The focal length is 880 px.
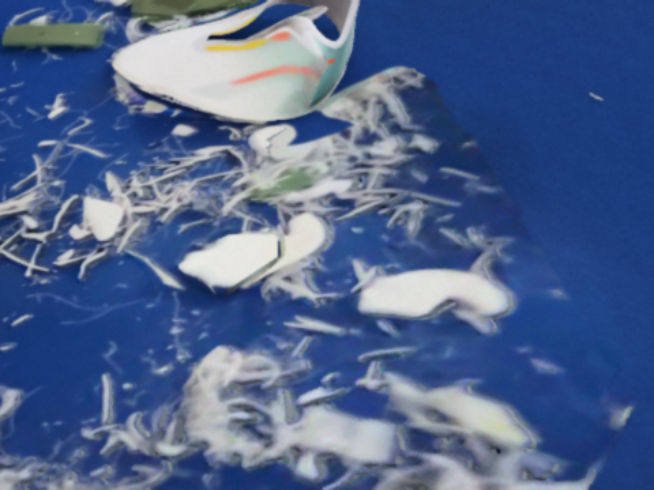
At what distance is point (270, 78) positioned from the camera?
3.492ft

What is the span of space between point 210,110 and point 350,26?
0.659 feet

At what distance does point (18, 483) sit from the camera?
71.6cm

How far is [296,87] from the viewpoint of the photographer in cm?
106.6

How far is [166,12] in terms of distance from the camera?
1.230 metres

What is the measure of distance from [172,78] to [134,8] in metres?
0.222

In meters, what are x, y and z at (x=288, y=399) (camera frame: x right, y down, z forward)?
(-0.035, 0.140, 0.793)

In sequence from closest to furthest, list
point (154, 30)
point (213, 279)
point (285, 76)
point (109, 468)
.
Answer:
point (109, 468), point (213, 279), point (285, 76), point (154, 30)

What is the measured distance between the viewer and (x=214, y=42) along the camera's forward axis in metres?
1.091

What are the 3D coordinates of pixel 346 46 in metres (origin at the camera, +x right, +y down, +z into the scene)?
(0.025, -0.250, 1.104)

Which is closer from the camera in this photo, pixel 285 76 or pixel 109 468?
pixel 109 468

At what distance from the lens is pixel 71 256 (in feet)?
2.932

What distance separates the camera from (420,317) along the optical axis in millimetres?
875

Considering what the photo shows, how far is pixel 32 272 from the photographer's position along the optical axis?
875 mm

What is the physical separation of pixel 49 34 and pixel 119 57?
125 mm

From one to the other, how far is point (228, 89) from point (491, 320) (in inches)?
17.05

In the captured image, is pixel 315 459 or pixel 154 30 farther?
pixel 154 30

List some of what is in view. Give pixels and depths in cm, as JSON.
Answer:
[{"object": "large white scrap", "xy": [217, 268], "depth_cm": 89.3}, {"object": "short green strip", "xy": [60, 37], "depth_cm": 116.7}]
